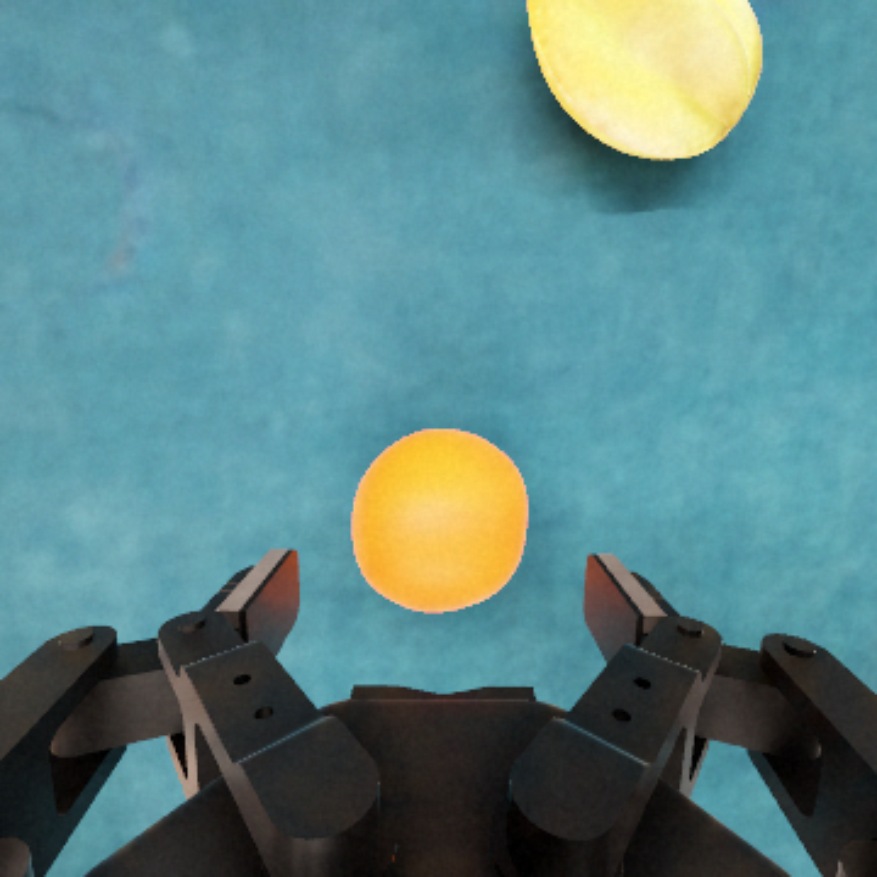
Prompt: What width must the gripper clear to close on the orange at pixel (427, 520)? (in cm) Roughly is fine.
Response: That'd be about 7 centimeters.

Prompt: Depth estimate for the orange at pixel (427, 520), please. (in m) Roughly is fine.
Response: Roughly 0.17 meters.

